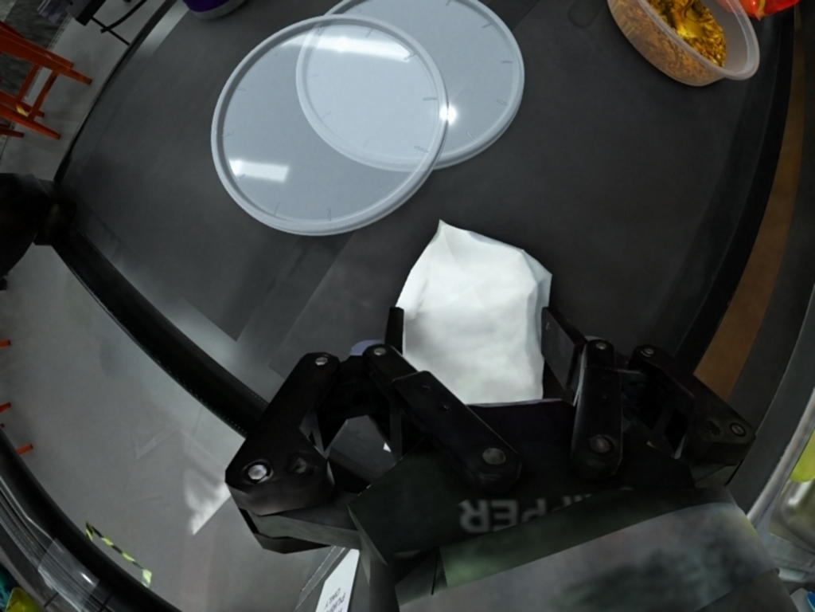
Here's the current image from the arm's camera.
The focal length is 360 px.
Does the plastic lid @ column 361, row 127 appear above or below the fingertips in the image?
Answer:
above
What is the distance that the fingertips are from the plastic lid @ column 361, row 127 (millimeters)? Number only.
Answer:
104
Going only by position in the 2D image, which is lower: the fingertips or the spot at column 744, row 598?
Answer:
the spot at column 744, row 598
